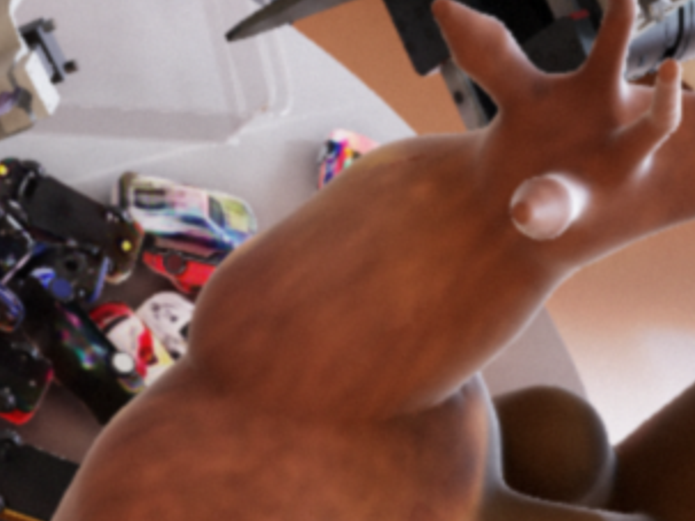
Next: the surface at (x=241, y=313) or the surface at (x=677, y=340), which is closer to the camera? the surface at (x=241, y=313)
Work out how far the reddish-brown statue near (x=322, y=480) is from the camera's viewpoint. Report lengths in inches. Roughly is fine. 33 in
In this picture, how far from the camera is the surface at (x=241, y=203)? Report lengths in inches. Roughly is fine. 52 in
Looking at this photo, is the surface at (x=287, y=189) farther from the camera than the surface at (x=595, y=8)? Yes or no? yes
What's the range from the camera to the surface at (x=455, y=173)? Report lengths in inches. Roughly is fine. 32 in
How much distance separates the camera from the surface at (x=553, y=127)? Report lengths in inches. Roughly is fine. 31 in
